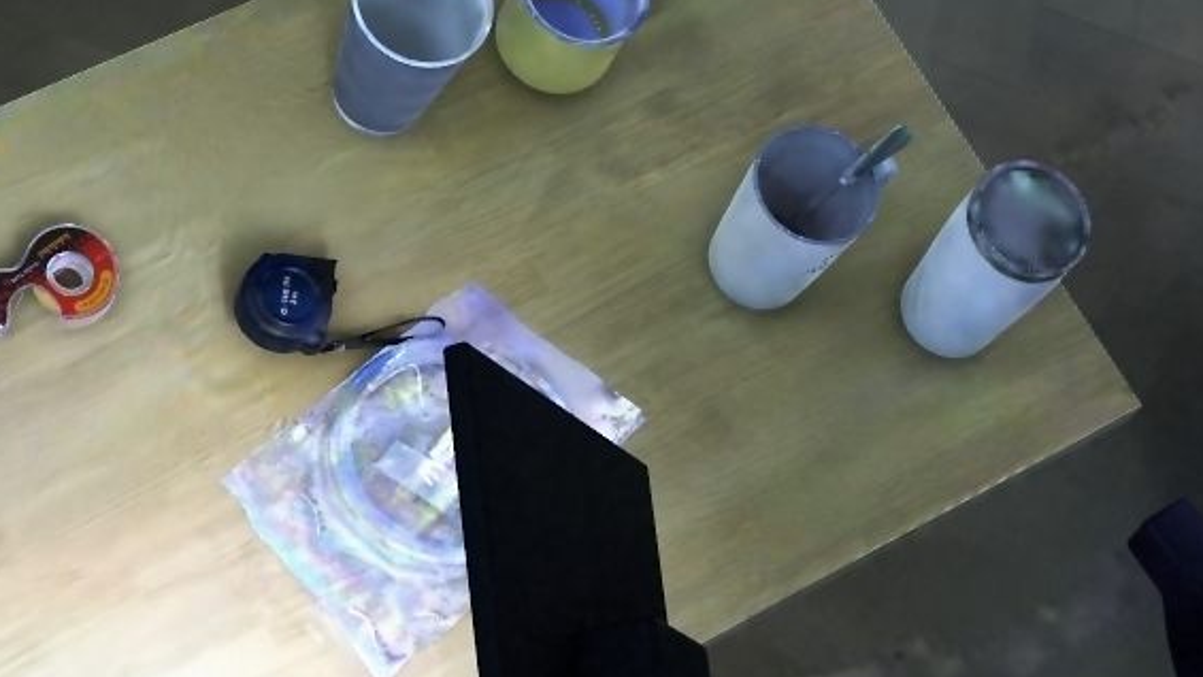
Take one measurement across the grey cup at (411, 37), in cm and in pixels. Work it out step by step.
Actual size ~ 8.5 cm
Opposite edges: (345, 24), (474, 51)
Size in the image = sqrt((474 - 345)**2 + (51 - 24)**2) = 132 px
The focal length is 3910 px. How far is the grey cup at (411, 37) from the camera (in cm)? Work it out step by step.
Depth = focal length * actual size / size in the image = 3910 * 8.5 / 132 = 251.8 cm
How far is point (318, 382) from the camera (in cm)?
246.8
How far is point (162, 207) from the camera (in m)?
2.49
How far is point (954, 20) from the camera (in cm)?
353.7
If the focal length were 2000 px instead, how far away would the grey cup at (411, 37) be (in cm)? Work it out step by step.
Depth = focal length * actual size / size in the image = 2000 * 8.5 / 132 = 128.8 cm
